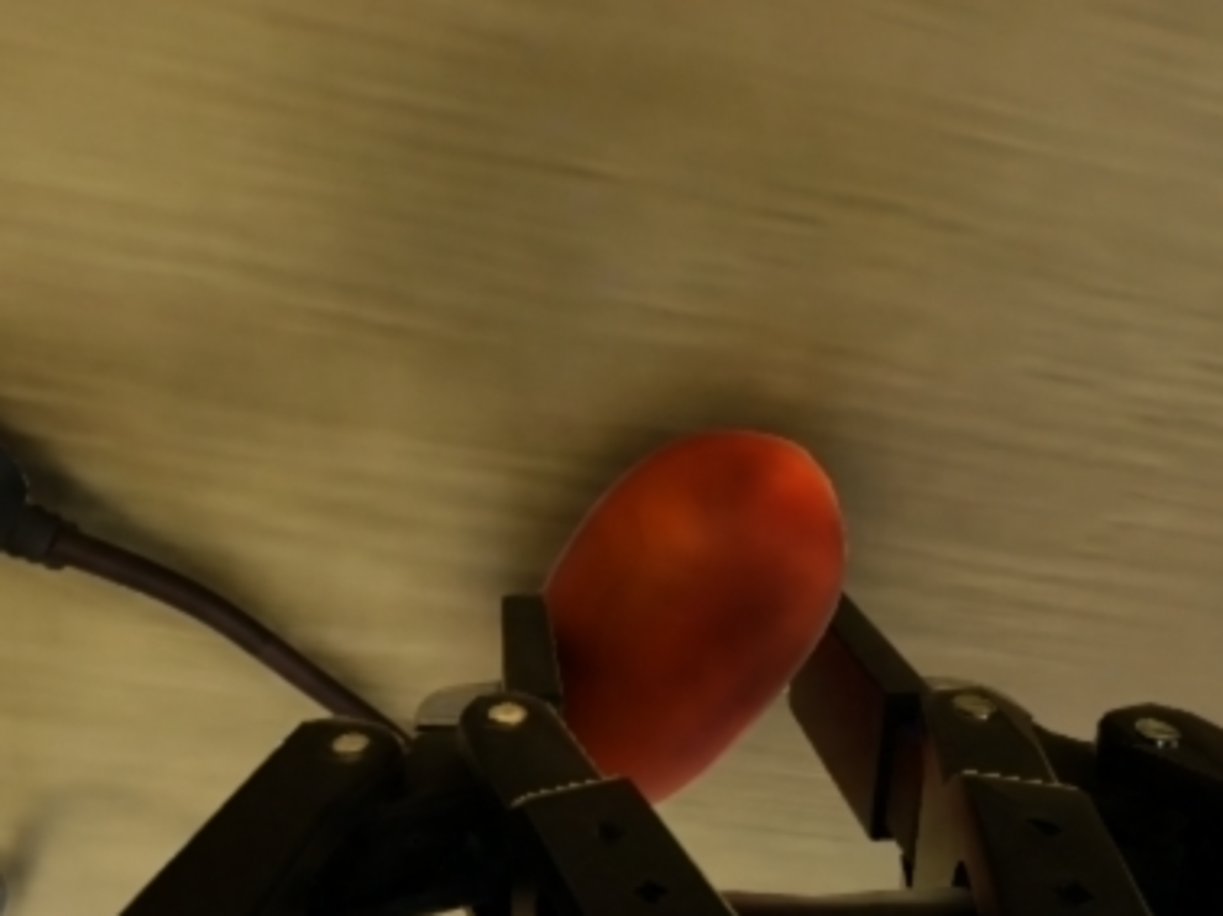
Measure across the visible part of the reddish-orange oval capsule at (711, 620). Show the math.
Actual size ≈ 4.0 cm
Endpoints: (589, 514), (788, 686)
Apparent size = √((788 − 589)² + (686 − 514)²) = 263 px
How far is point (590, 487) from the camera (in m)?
0.157
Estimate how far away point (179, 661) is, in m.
0.193
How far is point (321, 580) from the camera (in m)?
0.175
